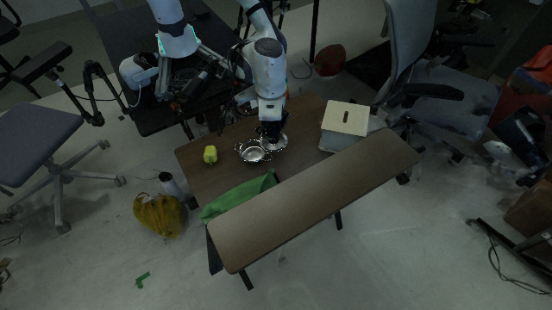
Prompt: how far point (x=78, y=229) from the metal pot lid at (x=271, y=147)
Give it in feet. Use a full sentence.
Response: A straight line from point (x=78, y=229) to the metal pot lid at (x=271, y=147) would be 5 feet long.

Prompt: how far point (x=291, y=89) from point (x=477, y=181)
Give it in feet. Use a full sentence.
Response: A straight line from point (x=291, y=89) to point (x=477, y=181) would be 5 feet long.

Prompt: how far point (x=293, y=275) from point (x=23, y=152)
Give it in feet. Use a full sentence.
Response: A straight line from point (x=293, y=275) to point (x=23, y=152) would be 5 feet long.

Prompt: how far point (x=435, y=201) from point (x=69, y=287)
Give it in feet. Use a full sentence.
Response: A straight line from point (x=435, y=201) to point (x=69, y=287) would be 7 feet long.

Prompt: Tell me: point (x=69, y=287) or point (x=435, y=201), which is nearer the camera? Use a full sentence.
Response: In the comparison between point (x=69, y=287) and point (x=435, y=201), the closer to the camera is point (x=69, y=287).

